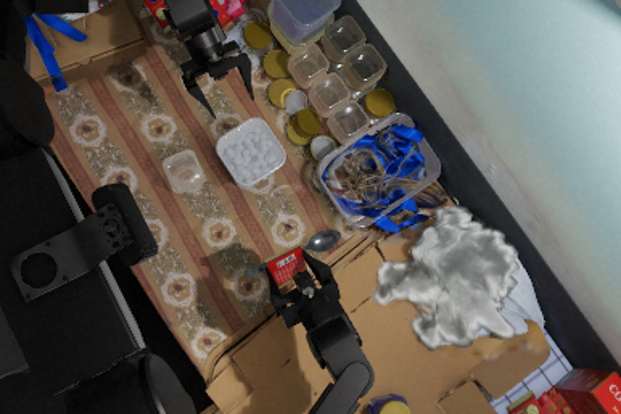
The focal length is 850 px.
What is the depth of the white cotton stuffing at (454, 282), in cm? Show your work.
Physical span ≈ 24.6 cm
Endpoints: (413, 243), (512, 337)
Span in the image = √((512 - 413)² + (337 - 243)²) = 137 px
Distance from the camera = focal length × physical span / span in the image = 850 × 24.6 / 137 = 152.6 cm
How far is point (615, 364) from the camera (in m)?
1.469
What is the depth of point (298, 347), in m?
1.574
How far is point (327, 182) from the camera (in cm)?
162.1
